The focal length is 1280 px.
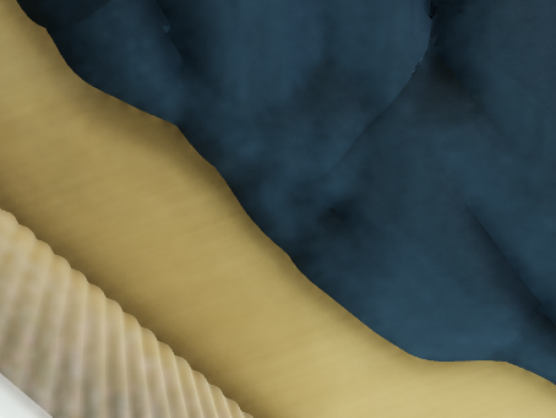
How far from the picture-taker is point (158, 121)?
341mm

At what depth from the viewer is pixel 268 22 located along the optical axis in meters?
0.292

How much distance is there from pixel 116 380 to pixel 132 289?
84 mm

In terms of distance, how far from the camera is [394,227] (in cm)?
32.0

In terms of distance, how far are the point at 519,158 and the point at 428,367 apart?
70mm

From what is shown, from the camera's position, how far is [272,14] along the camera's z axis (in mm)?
291

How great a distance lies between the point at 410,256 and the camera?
1.058 ft

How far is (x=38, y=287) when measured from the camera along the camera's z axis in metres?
0.285

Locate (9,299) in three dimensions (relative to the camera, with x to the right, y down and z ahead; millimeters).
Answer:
(-54, 18, 253)

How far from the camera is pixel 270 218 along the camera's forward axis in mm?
330

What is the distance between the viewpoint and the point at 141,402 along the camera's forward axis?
264 millimetres

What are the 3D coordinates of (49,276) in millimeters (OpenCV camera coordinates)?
(-56, 16, 310)

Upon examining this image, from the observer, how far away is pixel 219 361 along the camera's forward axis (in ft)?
1.155

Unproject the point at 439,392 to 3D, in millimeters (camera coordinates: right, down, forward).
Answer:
(45, 51, 359)
